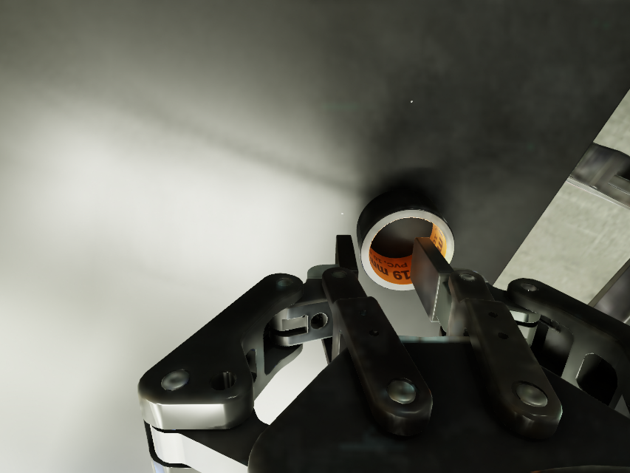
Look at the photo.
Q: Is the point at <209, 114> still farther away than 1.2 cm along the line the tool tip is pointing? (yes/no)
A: Yes.
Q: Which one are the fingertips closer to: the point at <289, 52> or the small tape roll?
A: That would be the small tape roll.
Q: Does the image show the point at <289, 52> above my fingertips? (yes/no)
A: Yes.
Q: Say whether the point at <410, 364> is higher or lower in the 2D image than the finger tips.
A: The point at <410, 364> is lower in the 2D image.
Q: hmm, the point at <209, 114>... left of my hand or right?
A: The point at <209, 114>? left.
